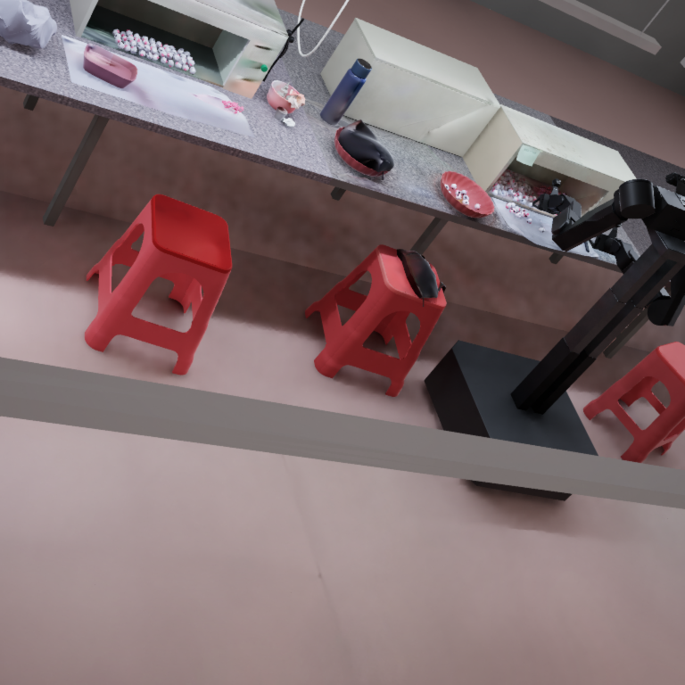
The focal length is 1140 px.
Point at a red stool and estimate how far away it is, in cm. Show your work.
Pixel: (202, 251)
Endpoints: (132, 338), (187, 204)
Size in pixels = √((187 - 132)² + (338 - 204)²) = 145 px
True size ≈ 50.0 cm
Depth = focal length × true size / size in pixels = 1140 × 50.0 / 145 = 393.1 cm
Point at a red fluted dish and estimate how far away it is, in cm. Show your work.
Pixel: (458, 178)
Endpoints: (441, 175), (488, 214)
Size in pixels = √((488 - 441)² + (214 - 175)²) = 61 px
True size ≈ 24.4 cm
Depth = focal length × true size / size in pixels = 1140 × 24.4 / 61 = 456.0 cm
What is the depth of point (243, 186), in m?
5.161
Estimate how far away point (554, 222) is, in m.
4.461
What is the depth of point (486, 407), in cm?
449.7
